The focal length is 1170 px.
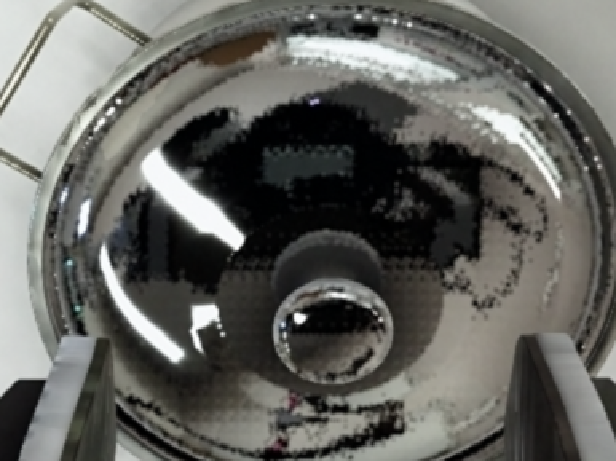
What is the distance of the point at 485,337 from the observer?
0.191 m

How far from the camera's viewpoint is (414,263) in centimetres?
18.2

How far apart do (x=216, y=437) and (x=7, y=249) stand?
0.205ft

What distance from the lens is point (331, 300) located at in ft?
0.568

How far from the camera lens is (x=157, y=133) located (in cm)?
17.4

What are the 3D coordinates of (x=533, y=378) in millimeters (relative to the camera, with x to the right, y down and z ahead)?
(29, 19, 155)

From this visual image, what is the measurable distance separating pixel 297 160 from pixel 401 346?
3.7 centimetres

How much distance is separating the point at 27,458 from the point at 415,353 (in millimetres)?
74

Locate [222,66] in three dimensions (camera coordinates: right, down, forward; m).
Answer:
(-0.013, -0.024, 0.171)

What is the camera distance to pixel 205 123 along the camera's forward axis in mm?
173

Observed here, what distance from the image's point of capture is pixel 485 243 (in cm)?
18.3

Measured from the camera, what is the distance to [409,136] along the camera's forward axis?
0.570 feet

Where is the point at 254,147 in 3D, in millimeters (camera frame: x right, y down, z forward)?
(-8, -12, 173)

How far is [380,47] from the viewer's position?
0.170m

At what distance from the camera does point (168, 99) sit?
17.3cm
